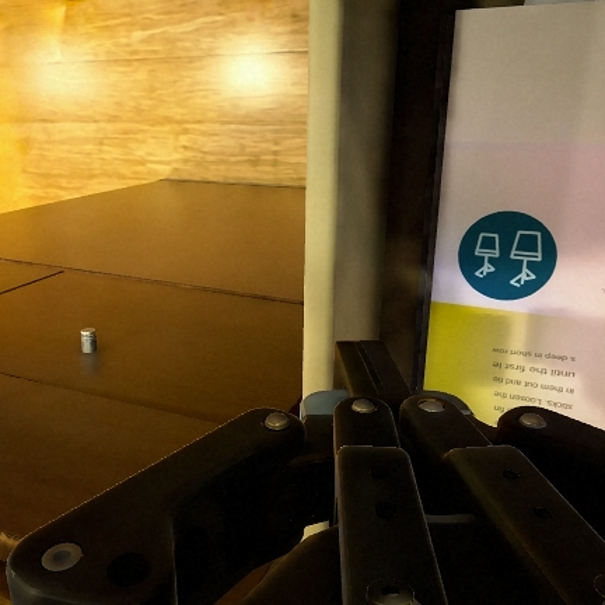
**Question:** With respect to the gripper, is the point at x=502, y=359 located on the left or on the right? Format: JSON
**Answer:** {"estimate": "right"}

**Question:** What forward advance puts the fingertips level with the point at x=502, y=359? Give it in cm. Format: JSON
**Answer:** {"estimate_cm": 7.2}

